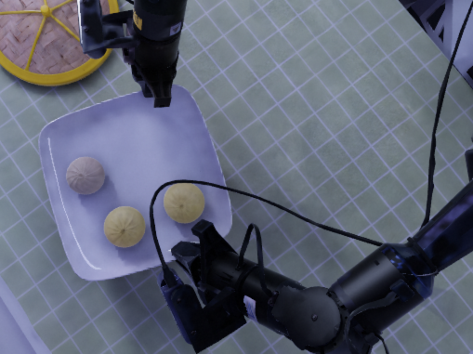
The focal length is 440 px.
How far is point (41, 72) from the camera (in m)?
0.709
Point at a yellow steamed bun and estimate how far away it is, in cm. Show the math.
Position in the image: (182, 210)
Opposite edges: (163, 203), (204, 203)
Apparent size = 204 − 163 = 41 px
Physical size ≈ 5.4 cm
Distance = focal length × physical size / apparent size = 440 × 5.4 / 41 = 58.0 cm
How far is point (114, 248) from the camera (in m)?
0.611
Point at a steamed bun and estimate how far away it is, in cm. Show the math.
Position in the image: (86, 177)
Opposite edges: (65, 175), (104, 175)
Apparent size = 104 − 65 = 39 px
Physical size ≈ 5.1 cm
Distance = focal length × physical size / apparent size = 440 × 5.1 / 39 = 57.5 cm
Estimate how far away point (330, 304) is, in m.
0.404
